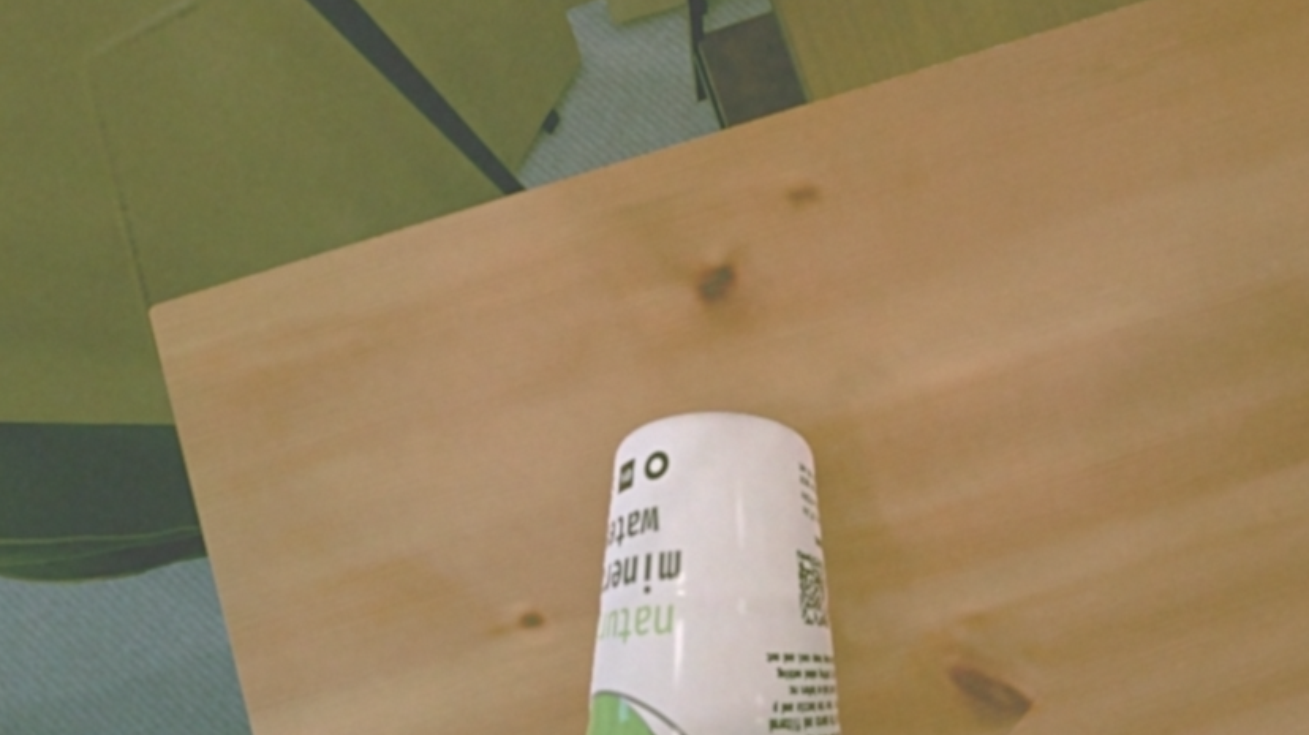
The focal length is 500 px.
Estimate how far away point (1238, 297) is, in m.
0.22
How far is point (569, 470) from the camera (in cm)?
21.4
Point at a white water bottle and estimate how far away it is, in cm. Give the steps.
Position in the image: (686, 640)
Opposite edges: (589, 710), (837, 710)
Size in the image = 837 - 589 = 248 px
Physical size ≈ 5.6 cm
Distance from the camera = focal length × physical size / size in the image = 500 × 5.6 / 248 = 11.3 cm
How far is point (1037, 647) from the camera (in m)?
0.21
